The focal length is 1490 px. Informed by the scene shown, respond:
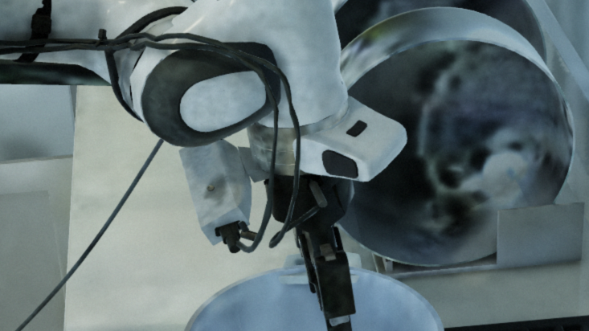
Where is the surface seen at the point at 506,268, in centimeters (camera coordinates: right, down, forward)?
(24.6, 12.0, 174.1)

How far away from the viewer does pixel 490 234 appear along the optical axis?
176.0cm

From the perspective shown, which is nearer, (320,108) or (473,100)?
(320,108)

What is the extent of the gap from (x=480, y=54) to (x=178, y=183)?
1.487ft

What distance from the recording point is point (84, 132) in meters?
2.077

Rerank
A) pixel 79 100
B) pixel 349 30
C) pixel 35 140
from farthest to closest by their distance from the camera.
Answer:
pixel 35 140
pixel 79 100
pixel 349 30

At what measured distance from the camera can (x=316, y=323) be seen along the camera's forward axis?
1.511 metres

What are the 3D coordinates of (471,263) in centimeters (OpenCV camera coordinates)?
(20.5, 11.3, 174.0)

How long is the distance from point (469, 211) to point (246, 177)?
0.630m

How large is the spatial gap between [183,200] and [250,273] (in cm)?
19.4

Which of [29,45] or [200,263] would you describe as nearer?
[29,45]

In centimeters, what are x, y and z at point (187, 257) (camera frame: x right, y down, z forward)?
(-12.8, 11.0, 179.2)

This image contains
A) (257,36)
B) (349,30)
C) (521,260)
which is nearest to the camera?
(257,36)

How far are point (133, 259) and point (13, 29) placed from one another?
653 mm

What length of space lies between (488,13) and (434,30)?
28.2cm

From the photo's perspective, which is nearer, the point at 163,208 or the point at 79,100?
the point at 163,208

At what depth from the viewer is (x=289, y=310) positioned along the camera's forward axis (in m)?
1.503

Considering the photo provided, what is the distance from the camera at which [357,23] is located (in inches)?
73.36

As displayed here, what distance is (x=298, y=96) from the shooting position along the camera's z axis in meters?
1.191

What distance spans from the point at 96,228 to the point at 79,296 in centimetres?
14.6

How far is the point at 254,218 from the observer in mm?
1861

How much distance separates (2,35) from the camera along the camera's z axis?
3.856 feet

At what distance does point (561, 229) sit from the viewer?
1.721m
